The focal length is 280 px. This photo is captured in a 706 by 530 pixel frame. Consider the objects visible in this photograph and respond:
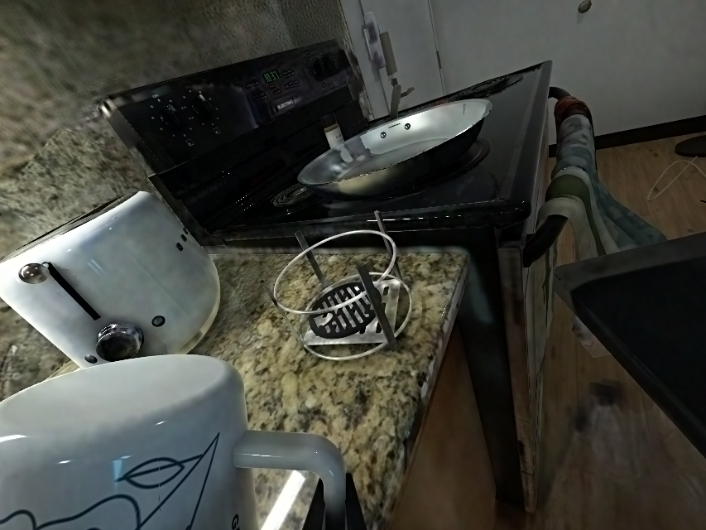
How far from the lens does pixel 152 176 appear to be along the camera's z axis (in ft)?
1.833

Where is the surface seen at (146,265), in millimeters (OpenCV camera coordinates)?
(-243, 0, 319)

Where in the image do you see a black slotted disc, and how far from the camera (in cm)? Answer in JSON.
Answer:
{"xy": [334, 334], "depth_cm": 28.1}

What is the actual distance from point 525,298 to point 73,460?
0.402 meters

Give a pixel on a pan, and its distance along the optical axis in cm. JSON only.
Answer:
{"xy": [375, 155], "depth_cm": 59.1}

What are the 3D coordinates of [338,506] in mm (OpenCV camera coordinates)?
(-6, 90, 105)

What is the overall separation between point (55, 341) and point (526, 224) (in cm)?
54.0

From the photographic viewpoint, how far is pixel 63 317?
282 mm

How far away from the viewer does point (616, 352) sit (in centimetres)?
19.2

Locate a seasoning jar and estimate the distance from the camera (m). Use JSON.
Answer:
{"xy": [332, 125], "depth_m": 0.772}

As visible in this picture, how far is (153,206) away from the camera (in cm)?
38.7

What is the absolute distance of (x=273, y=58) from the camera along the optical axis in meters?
0.747

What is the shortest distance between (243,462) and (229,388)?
0.087ft

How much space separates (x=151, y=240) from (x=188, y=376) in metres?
0.296

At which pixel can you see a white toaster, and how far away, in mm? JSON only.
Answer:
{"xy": [90, 269], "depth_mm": 281}

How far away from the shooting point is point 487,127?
20.37 inches

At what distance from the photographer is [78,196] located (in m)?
0.486

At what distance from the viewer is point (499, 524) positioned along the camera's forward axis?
774 millimetres

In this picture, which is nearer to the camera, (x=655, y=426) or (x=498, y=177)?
(x=498, y=177)

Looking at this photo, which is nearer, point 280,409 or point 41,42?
point 280,409
